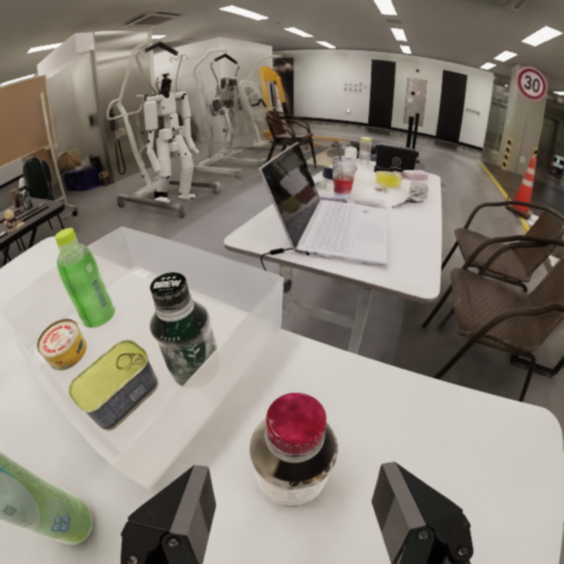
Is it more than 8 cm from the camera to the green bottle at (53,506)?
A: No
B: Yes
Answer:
B: Yes
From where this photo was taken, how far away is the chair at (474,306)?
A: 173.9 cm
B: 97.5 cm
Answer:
B: 97.5 cm
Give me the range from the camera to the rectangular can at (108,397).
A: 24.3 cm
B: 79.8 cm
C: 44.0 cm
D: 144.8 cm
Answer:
A: 24.3 cm
